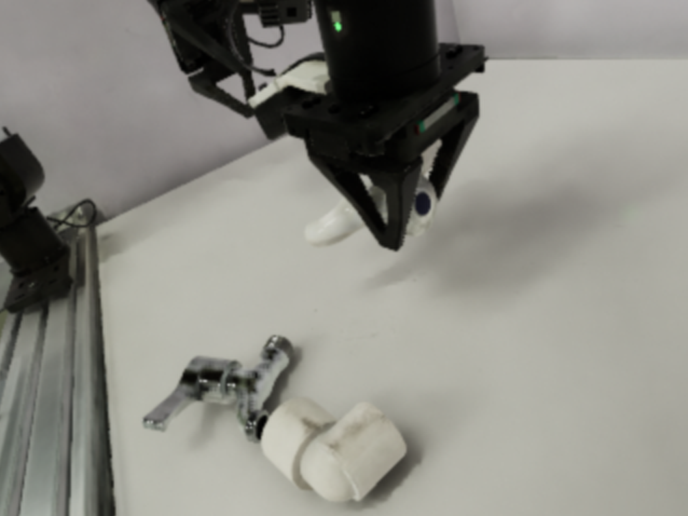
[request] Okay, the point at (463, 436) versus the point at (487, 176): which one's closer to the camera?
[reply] The nearer one is the point at (463, 436).
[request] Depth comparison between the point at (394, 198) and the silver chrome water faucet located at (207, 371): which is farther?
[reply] The farther one is the silver chrome water faucet located at (207, 371).
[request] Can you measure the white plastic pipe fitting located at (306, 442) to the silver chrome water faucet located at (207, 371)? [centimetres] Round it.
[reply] ~11 centimeters
